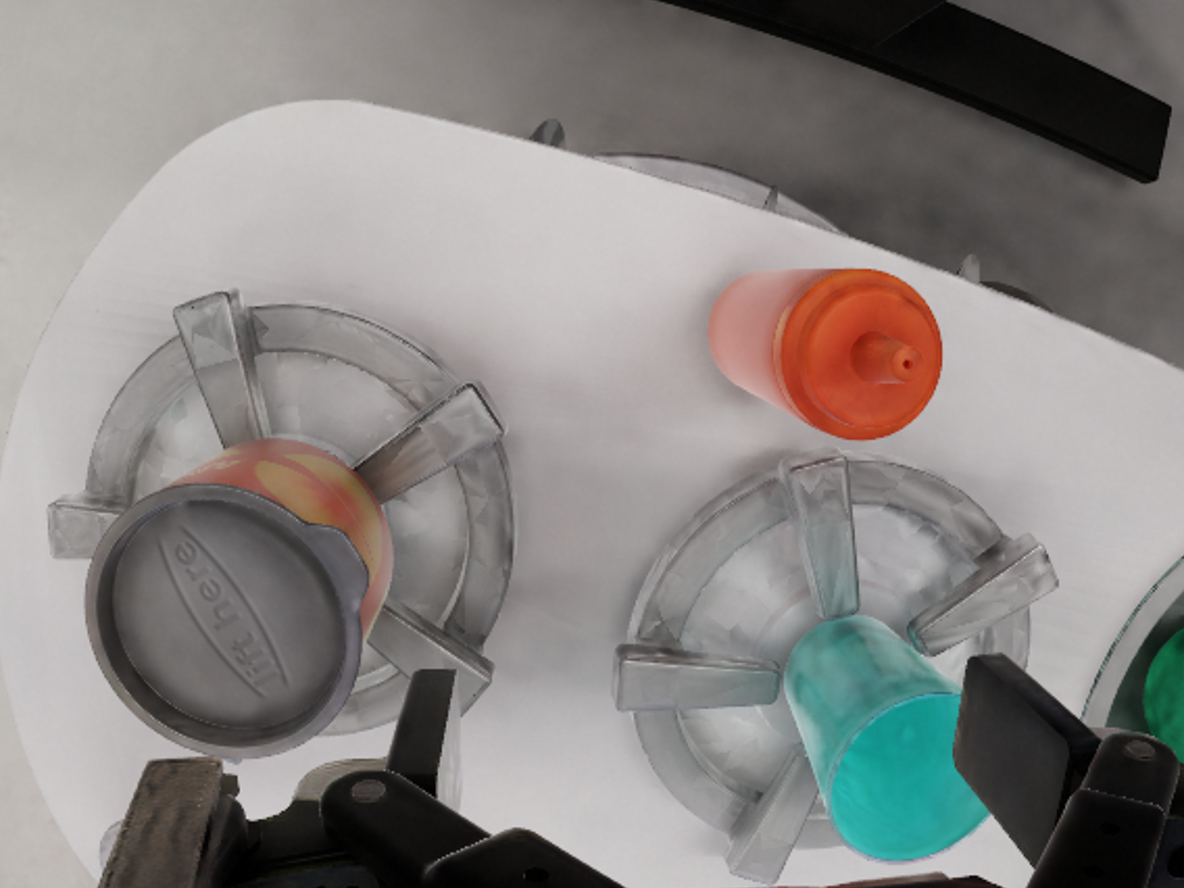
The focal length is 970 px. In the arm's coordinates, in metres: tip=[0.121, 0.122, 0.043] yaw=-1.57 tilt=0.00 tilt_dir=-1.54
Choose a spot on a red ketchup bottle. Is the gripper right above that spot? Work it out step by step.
Red ketchup bottle: pixel (745, 326)
Spot straight below the gripper: (639, 516)
Gap right in the picture: about 0.019 m
Gap up in the picture: about 0.059 m
Picture right, in the arm's axes = (cos(yaw), sin(yaw)) = (cos(-1.57), sin(-1.57)) = (0.001, -1.000)
Picture up, in the arm's axes = (-sin(yaw), cos(yaw)) = (1.000, 0.001)
Move = gap right * picture right + gap up * picture up = 0.019 * (0.001, -1.000) + 0.059 * (1.000, 0.001) = (0.059, -0.019) m
New position = tip + move = (0.121, 0.122) + (0.059, -0.019) = (0.180, 0.103) m
Distance to move = sqrt(0.059^2 + (-0.019)^2) = 0.062 m
Lined up (within 0.02 m)? 0.062 >= 0.02, so no
